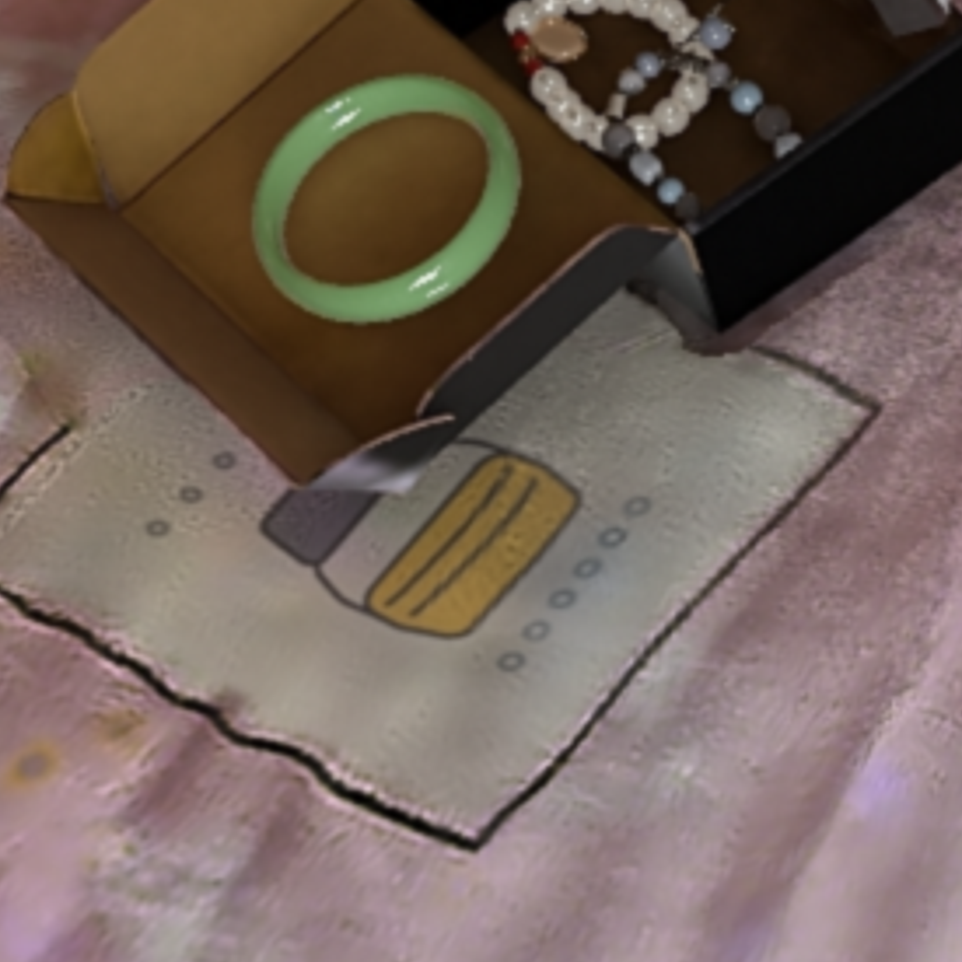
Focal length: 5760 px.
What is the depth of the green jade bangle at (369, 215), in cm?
158.0
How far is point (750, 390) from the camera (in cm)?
154.0
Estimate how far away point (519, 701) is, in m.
1.473
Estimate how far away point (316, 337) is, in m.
1.565
